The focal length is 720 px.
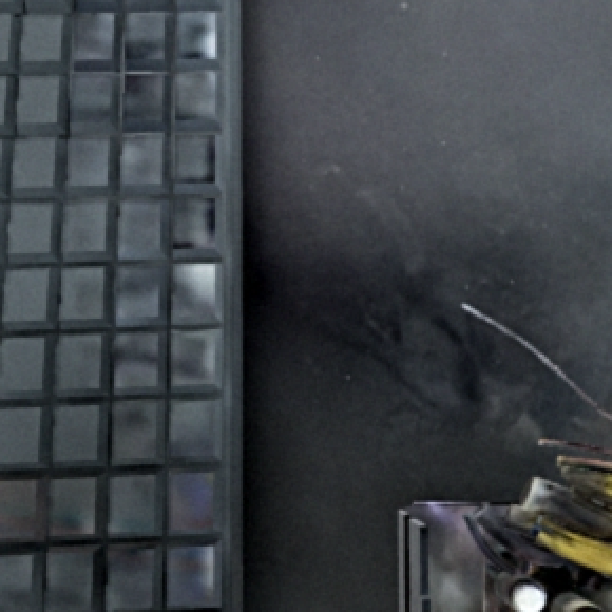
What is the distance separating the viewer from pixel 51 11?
24.2 centimetres

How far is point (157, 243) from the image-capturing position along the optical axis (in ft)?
0.711

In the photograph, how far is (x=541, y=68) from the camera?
244mm

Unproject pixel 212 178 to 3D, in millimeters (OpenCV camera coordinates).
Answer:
(-26, -37, 220)

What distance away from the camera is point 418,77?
248mm

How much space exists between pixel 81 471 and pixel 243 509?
48 mm

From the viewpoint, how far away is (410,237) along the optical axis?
0.234 meters

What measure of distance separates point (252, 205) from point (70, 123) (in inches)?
2.28

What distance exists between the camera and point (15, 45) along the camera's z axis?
239 mm

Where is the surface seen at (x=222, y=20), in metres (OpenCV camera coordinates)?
(-0.024, -0.088, 0.237)

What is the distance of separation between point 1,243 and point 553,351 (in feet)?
0.558

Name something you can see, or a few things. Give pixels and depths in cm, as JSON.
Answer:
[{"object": "dark grey keyboard", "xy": [36, 22], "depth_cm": 23.8}]

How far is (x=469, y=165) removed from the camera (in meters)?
0.238

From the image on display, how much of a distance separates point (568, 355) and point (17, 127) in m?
0.182

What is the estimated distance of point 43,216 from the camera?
0.729 ft
